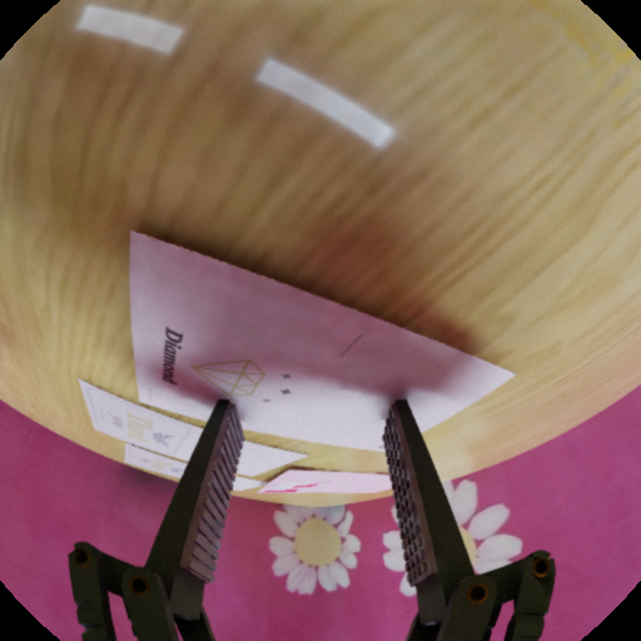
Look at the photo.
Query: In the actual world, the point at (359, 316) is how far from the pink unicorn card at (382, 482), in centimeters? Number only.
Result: 23.2
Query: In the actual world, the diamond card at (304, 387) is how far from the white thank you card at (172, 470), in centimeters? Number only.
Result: 23.5
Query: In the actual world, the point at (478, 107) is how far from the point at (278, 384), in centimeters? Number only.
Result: 9.7
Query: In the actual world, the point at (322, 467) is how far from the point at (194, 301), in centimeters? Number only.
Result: 17.1
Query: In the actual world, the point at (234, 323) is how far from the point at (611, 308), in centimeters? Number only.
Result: 14.0
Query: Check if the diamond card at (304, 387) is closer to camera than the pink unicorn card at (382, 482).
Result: yep
